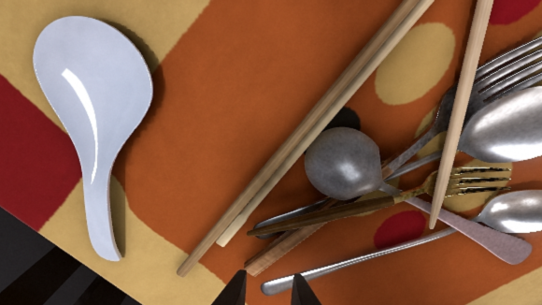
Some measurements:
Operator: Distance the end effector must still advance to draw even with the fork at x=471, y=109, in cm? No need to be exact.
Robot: 6 cm.
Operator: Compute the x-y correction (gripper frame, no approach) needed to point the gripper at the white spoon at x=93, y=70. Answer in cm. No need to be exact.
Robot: Left: 9 cm and up: 8 cm.
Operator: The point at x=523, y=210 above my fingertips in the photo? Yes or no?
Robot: Yes.
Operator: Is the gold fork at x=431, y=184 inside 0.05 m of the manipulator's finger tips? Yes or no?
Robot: No.
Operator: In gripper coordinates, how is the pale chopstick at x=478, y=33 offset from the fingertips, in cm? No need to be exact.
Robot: Right: 9 cm, up: 9 cm and forward: 5 cm.
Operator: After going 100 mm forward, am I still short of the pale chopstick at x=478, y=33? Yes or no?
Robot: No.
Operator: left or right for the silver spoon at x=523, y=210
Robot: Right.
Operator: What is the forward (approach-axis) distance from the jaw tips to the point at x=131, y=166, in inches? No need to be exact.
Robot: 3 in.
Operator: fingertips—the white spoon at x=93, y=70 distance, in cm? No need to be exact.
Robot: 14 cm.
